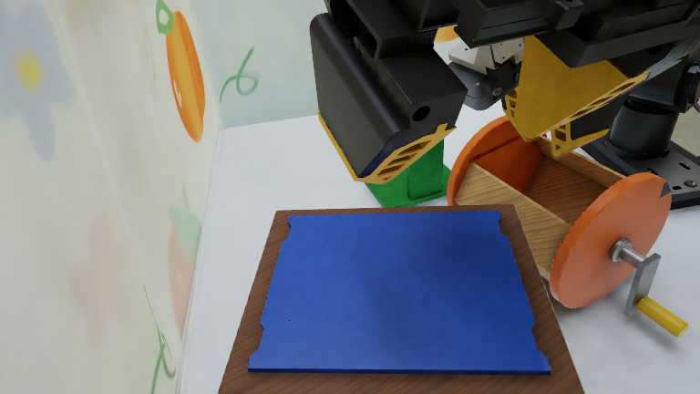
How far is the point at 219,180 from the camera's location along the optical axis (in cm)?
64.8

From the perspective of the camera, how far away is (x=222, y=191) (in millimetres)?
625

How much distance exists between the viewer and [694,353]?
37.2 cm

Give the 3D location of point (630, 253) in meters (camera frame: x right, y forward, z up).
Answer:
(0.225, 0.371, -0.045)

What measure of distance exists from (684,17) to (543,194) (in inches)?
14.53

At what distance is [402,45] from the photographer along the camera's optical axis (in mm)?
136

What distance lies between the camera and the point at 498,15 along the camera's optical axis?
11.7cm

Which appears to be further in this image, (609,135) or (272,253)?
(609,135)

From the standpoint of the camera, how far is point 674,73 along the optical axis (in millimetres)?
467

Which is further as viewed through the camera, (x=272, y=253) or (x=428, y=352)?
(x=272, y=253)

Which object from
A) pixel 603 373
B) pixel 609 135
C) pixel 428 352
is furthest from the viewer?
pixel 609 135

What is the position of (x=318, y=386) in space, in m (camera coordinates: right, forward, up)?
(-0.014, 0.198, -0.081)

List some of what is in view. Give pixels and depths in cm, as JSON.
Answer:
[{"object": "blue rectangular sheet", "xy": [432, 265], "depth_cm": 24.7}]

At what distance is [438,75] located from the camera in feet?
0.446

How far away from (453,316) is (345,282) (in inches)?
2.27

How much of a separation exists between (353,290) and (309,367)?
0.157 feet

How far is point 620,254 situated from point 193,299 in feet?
1.288

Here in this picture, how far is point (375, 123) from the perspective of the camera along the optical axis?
5.49 inches
